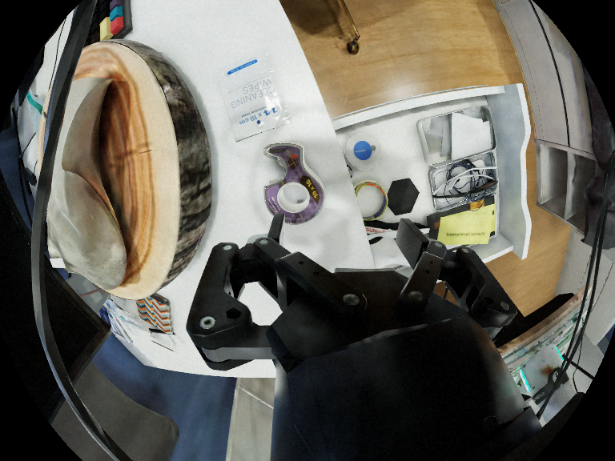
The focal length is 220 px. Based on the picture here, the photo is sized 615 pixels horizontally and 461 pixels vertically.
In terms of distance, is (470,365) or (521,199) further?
(521,199)

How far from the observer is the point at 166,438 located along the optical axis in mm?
349

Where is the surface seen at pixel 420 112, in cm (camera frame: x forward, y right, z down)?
(29.2, 18.2, -19.1)

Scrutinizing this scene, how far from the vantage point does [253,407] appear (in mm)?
732

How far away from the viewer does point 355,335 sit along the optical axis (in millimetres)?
66

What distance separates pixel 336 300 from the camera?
2.86 inches

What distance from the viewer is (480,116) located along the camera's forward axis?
0.274 meters

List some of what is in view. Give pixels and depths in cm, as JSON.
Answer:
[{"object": "purple tape dispenser", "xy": [293, 213], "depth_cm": 20.4}, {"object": "white angular sheet", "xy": [475, 135], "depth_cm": 28.0}, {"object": "yellow sachet", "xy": [480, 226], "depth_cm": 34.2}, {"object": "wipe sachet", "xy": [258, 81], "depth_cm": 17.2}]

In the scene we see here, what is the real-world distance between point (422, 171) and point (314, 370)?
37.4 cm

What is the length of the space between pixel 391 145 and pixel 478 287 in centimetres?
29.0

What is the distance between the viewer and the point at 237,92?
0.177 m

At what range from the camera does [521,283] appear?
3.695 ft

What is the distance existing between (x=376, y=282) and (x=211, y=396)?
1.041 m

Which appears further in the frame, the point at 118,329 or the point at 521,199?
the point at 118,329

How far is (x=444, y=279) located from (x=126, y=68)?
1.001 feet

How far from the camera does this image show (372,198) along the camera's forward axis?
36.3 cm

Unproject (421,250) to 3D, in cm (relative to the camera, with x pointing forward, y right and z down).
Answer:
(12.6, 7.1, 1.3)

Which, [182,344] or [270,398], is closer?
[182,344]
